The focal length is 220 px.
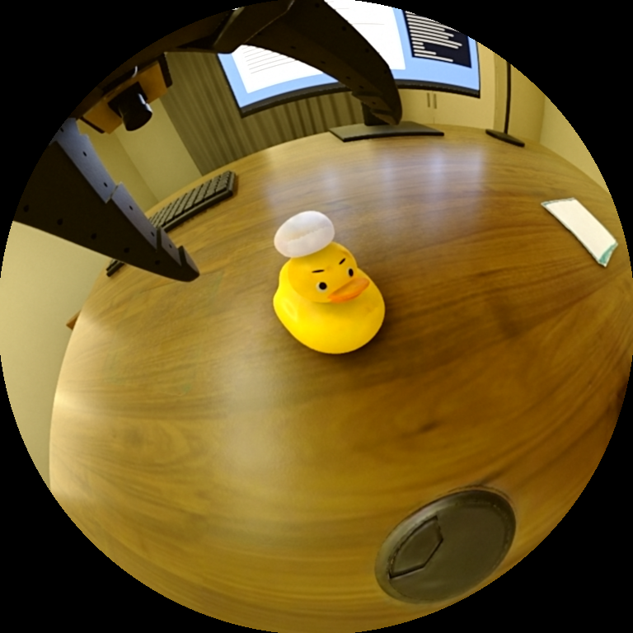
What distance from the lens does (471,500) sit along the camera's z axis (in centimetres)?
5.4

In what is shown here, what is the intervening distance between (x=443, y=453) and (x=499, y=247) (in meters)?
0.149

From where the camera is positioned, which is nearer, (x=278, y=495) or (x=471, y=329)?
(x=278, y=495)

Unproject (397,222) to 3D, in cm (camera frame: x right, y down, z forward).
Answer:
(6.4, -7.4, 15.5)

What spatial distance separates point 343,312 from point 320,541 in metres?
0.108

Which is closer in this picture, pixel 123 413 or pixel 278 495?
pixel 278 495

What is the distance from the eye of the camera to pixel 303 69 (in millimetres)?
217

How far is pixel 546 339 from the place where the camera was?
0.261 feet

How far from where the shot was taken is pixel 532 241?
11.6cm

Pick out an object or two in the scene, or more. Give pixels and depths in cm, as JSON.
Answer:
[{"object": "outlet cap", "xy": [428, 536], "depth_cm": 5.1}, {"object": "keyboard", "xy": [226, 185], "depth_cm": 26.2}, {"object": "cable grommet cover", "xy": [462, 507], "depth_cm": 5.4}, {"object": "yellow duck toy", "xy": [318, 270], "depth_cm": 7.4}]

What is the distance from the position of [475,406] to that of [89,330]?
44.5 cm

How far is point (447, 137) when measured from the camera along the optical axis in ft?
0.926

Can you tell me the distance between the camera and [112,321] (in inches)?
7.57

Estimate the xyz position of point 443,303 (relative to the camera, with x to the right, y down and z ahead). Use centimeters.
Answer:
(7.2, -0.7, 11.1)

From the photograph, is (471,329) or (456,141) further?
(456,141)

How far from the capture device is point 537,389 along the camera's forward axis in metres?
0.069

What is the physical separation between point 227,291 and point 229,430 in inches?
3.95

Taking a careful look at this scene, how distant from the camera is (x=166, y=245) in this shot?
0.160 feet
